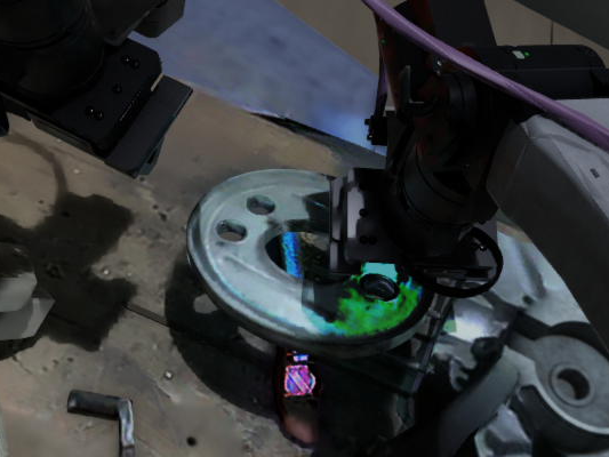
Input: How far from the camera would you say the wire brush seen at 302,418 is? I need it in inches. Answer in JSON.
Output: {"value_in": 26}
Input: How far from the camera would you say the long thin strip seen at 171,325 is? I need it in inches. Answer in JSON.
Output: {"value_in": 28}
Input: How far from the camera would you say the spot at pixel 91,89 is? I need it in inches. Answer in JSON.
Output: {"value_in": 19}
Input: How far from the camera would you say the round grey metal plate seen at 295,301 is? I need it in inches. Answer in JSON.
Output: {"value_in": 23}
